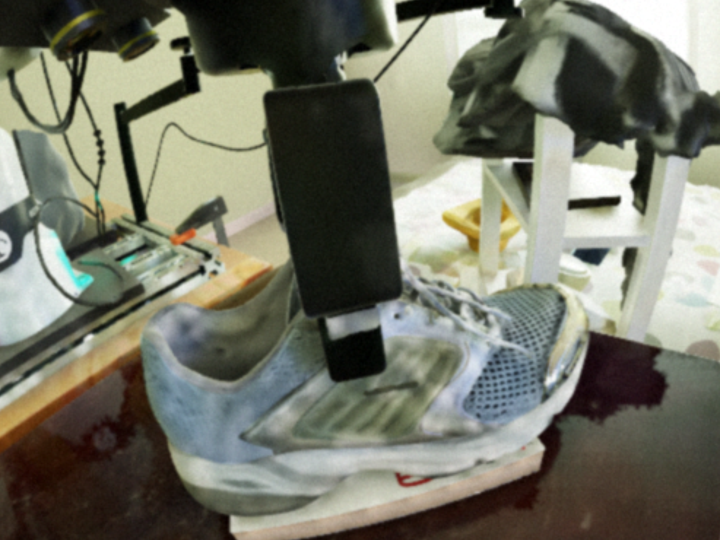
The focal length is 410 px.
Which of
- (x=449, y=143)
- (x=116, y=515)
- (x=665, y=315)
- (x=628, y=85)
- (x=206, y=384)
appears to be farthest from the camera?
(x=665, y=315)

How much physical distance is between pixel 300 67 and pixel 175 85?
44.6cm

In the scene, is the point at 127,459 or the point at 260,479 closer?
the point at 260,479

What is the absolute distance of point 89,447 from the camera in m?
0.26

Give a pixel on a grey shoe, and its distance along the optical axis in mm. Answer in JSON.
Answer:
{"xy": [235, 406], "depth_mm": 163}

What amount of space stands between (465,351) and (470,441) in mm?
46

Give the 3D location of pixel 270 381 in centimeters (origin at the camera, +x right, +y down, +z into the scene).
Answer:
(-3.7, 4.6, 16.4)

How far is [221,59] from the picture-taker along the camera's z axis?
11.6cm

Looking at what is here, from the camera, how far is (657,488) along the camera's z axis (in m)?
0.17

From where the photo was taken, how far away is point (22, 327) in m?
0.35

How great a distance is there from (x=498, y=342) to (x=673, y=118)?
0.28 m

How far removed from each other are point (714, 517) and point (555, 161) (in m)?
0.33

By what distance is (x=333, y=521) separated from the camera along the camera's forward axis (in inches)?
7.37

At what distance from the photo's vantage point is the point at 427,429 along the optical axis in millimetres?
183

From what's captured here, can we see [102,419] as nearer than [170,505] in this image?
No

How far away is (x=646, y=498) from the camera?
16.7 cm

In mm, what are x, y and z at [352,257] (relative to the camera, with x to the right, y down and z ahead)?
(-2, -3, 101)

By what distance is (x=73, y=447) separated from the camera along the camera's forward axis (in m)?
0.26
